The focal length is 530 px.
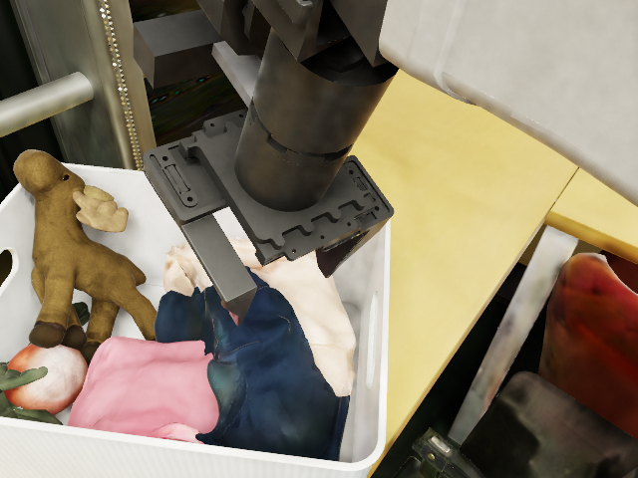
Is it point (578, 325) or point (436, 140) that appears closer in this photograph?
point (578, 325)

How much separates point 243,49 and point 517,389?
0.47m

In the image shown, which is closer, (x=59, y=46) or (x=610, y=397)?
(x=59, y=46)

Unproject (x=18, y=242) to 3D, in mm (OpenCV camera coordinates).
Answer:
(-308, 4, 543)

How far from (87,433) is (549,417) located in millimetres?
436

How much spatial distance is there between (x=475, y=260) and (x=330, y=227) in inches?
18.29

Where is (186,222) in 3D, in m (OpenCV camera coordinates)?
(-0.074, -0.009, 0.298)

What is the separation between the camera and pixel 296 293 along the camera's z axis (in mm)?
531

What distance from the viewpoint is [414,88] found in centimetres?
108.5

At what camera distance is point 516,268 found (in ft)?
5.70

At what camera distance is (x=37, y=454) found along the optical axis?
0.40 metres

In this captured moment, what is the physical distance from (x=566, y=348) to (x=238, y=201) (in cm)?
69.4

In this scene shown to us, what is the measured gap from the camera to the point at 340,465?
1.132 ft

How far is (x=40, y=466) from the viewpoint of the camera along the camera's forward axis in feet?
1.38

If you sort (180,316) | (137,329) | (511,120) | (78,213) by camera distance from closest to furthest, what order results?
(511,120), (180,316), (78,213), (137,329)

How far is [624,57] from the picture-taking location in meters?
0.12

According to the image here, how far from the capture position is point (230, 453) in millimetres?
347
